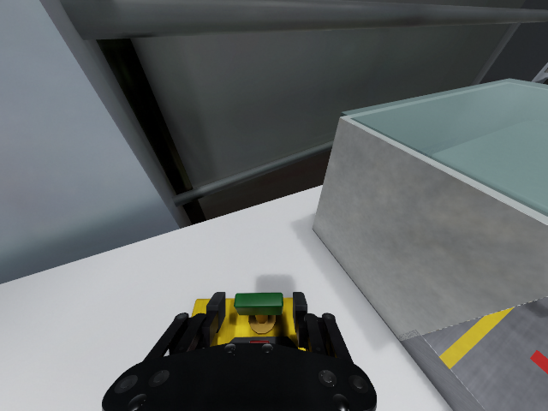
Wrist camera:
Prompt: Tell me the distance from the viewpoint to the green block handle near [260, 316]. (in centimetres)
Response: About 13.9 cm.

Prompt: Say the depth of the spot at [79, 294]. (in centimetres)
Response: About 20.7 cm.

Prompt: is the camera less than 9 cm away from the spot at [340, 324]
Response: Nope.

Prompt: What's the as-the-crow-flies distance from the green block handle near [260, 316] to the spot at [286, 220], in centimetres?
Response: About 15.9 cm.

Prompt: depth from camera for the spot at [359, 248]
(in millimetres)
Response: About 187 mm.

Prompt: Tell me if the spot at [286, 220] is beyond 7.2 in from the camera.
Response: Yep.

